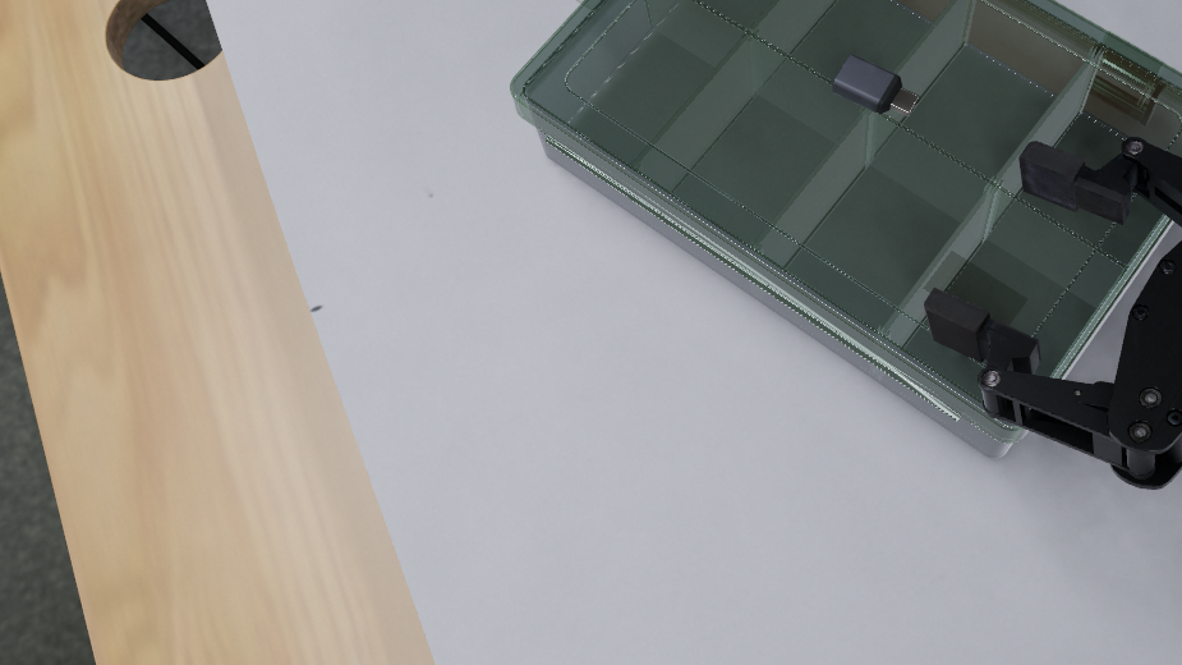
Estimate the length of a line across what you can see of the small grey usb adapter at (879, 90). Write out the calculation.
True span ≈ 2.6 cm
Endpoints: (839, 71), (914, 106)
Apparent span = √((914 - 839)² + (106 - 71)²) = 83 px
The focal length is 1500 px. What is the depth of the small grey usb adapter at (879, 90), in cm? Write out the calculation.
Depth = focal length · true span / apparent span = 1500 · 2.6 / 83 = 47.0 cm
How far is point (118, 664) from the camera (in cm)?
48.1
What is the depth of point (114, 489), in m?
0.506
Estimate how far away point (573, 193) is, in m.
0.523
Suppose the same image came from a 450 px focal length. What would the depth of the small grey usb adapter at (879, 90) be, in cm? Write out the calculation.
Depth = focal length · true span / apparent span = 450 · 2.6 / 83 = 14.1 cm
